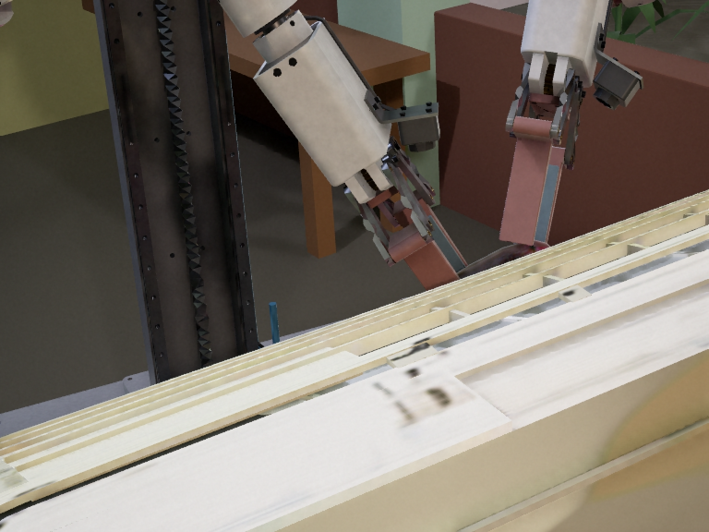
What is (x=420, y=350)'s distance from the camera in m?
0.47

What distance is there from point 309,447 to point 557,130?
1.272 ft

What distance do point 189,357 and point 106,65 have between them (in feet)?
1.34

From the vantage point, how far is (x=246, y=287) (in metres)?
1.59

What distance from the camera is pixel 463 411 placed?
432 millimetres

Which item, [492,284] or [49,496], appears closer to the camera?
[49,496]

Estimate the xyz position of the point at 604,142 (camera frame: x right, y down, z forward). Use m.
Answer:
(0.532, -0.263, 2.691)

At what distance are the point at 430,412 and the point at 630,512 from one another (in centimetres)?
10.1

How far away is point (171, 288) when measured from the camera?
1590 mm

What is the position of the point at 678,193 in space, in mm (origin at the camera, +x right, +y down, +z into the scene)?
(655, -147, 2559)

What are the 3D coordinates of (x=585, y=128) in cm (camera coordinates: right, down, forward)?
(49.9, -29.6, 272.6)

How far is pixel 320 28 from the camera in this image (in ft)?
2.52

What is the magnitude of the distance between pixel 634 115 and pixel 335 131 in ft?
6.41

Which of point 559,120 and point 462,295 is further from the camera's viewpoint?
point 559,120

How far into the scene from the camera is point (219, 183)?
1.56 m

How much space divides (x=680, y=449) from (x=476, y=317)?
0.09 meters

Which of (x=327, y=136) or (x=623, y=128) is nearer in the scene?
(x=327, y=136)

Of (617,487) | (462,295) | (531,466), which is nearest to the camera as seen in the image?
(531,466)

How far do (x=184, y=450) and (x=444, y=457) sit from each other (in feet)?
0.28

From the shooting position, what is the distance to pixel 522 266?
552 millimetres

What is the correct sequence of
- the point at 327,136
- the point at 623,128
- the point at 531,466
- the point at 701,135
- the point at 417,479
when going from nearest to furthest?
the point at 417,479, the point at 531,466, the point at 327,136, the point at 701,135, the point at 623,128

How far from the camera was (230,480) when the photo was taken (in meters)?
0.40

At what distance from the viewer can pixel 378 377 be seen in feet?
1.49
